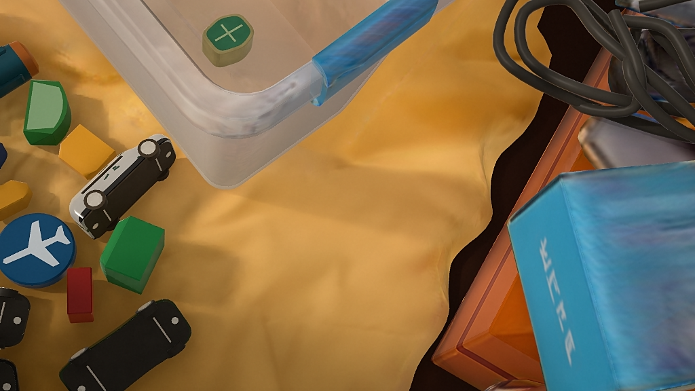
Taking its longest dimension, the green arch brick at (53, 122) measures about 0.037 metres.
